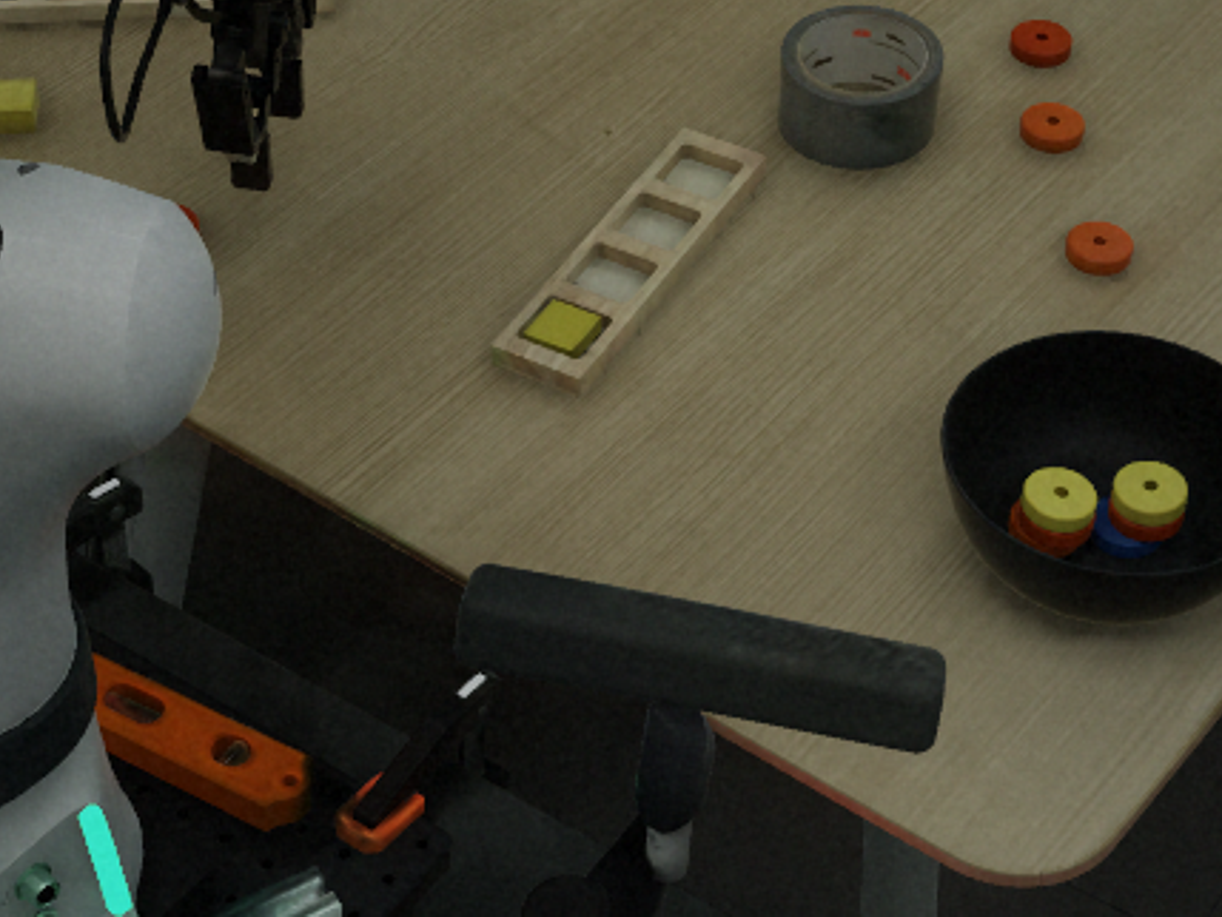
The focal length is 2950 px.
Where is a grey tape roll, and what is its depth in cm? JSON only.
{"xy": [907, 121], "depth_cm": 167.0}
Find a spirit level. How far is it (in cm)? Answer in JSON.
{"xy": [235, 756], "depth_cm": 139.0}
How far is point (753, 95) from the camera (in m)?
1.734
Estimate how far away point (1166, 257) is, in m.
1.637
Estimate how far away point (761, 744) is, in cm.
136.2
